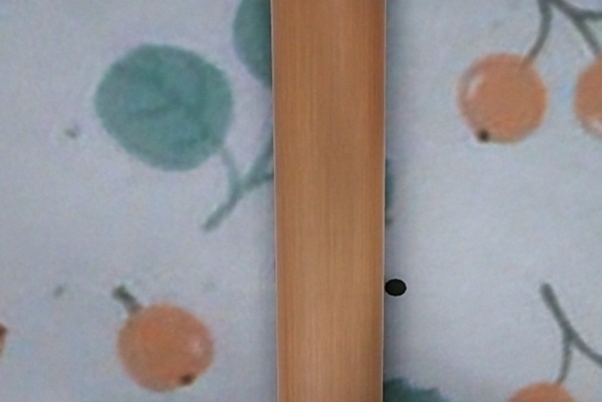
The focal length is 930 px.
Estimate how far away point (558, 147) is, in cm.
22.8
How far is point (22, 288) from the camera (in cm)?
24.0
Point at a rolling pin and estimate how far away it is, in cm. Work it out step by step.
Pixel: (321, 62)
Opposite edges: (274, 191), (384, 191)
Apparent span = 384 - 274 = 110 px
True span ≈ 2.5 cm
Distance = focal length · true span / apparent span = 930 · 2.5 / 110 = 21.1 cm
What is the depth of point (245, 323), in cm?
24.2
